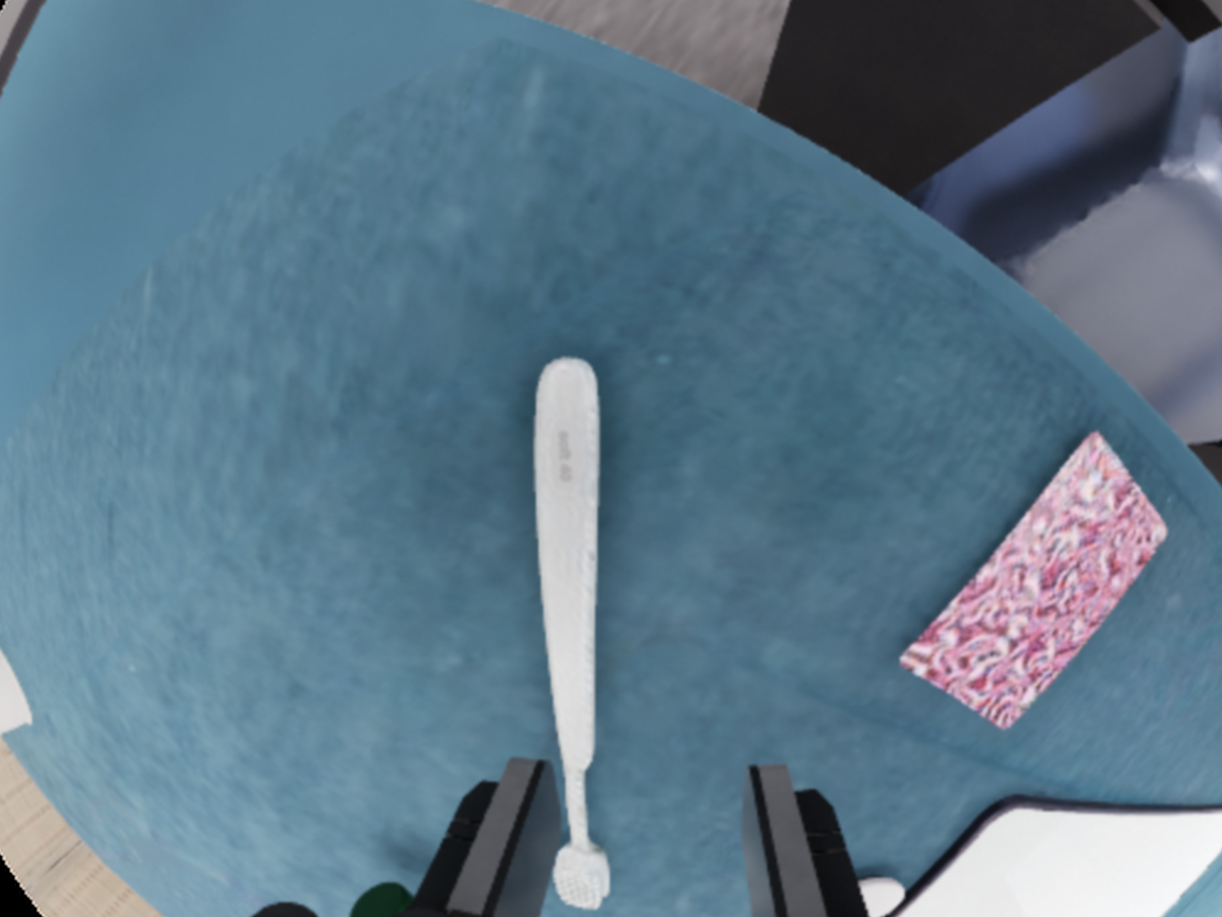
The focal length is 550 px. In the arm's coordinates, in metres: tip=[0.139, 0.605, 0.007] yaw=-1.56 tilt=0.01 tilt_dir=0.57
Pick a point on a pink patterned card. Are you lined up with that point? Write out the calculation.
Pink patterned card: at (989, 655)
Going straight down, the gripper lands at: (660, 655)
Offset right in the picture ~ 0.099 m
Offset up in the picture ~ -0.007 m
Picture right, in the arm's axes = (cos(yaw), sin(yaw)) = (cos(-1.56), sin(-1.56)) = (0.011, -1.000)
Picture up, in the arm's axes = (-sin(yaw), cos(yaw)) = (1.000, 0.011)
Move = offset right * picture right + offset up * picture up = 0.099 * (0.011, -1.000) + (-0.007) * (1.000, 0.011) = (-0.006, -0.099) m
Goal = tip + move = (0.139, 0.605) + (-0.006, -0.099) = (0.133, 0.506) m
Distance to move = sqrt((-0.006)**2 + (-0.099)**2) = 0.099 m
Lined up (within 0.02 m)? 0.099 >= 0.02, so no
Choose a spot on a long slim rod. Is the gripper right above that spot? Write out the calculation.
Long slim rod: at (571, 665)
Going straight down, the gripper lands at: (660, 655)
Offset right in the picture ~ -0.023 m
Offset up in the picture ~ -0.001 m
Picture right, in the arm's axes = (cos(yaw), sin(yaw)) = (cos(-1.56), sin(-1.56)) = (0.011, -1.000)
Picture up, in the arm's axes = (-sin(yaw), cos(yaw)) = (1.000, 0.011)
Move = offset right * picture right + offset up * picture up = -0.023 * (0.011, -1.000) + (-0.001) * (1.000, 0.011) = (-0.001, 0.023) m
Goal = tip + move = (0.139, 0.605) + (-0.001, 0.023) = (0.138, 0.628) m
Distance to move = sqrt((-0.001)**2 + 0.023**2) = 0.023 m
Lined up (within 0.02 m)? 0.023 >= 0.02, so no
